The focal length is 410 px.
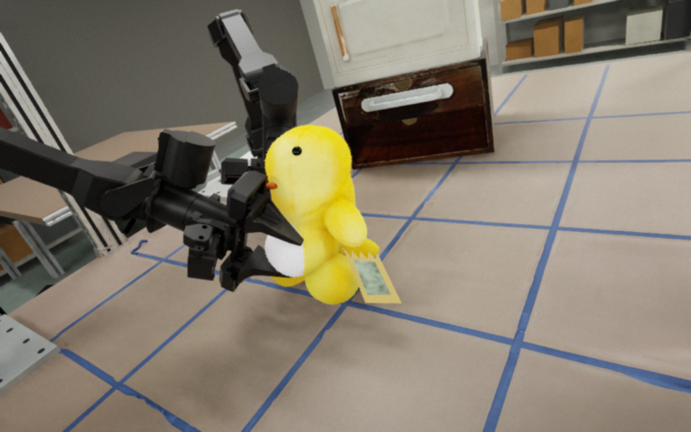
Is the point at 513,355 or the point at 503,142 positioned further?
the point at 503,142

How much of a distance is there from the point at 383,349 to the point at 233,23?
0.63m

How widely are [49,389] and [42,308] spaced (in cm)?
30.0

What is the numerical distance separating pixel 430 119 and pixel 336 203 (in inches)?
19.36

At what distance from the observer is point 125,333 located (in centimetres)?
68.6

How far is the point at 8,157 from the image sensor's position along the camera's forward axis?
1.597 ft

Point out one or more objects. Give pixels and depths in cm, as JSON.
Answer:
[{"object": "yellow plush toy", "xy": [323, 182], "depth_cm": 53.5}, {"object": "dark brown drawer box", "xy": [380, 133], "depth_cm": 99.5}]

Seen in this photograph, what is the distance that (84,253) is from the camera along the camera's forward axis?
1.84m

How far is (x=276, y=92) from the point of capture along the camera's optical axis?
589 millimetres

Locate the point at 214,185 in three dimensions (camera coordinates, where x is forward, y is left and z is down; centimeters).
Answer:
(118.7, 37.7, -8.9)

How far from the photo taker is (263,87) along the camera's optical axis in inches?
23.13

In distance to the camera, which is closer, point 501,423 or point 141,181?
point 501,423

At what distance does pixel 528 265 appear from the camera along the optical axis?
578mm

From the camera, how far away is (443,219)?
74.2 cm

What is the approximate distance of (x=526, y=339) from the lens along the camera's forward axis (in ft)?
1.54

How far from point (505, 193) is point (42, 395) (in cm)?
81.8

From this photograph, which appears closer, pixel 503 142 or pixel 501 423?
pixel 501 423

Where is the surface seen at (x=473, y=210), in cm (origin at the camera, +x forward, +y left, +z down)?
(74.1, -23.0, -0.9)
